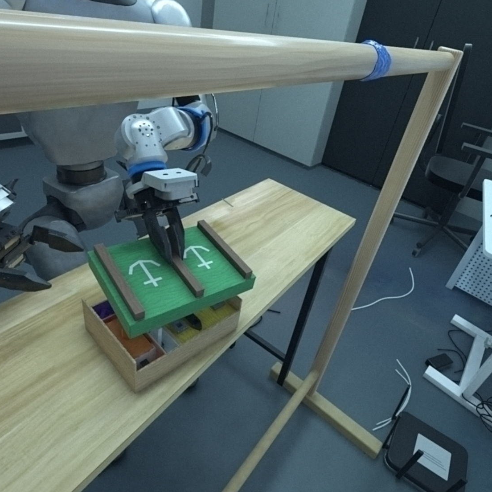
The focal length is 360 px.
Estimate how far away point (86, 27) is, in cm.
12.3
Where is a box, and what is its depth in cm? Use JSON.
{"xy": [150, 371], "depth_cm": 45.3}
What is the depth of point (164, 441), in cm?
103.9
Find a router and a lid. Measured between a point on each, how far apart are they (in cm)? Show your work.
Router: at (433, 460), depth ≈ 110.2 cm
Lid: at (209, 276), depth ≈ 50.2 cm
Gap in the image plane ≈ 86.8 cm
Depth gap = 110.2 − 50.2 = 60.0 cm
Total distance = √(gap in the image plane² + depth gap²) = √(86.8² + 60.0²) = 105.5 cm
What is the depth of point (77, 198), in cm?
70.3
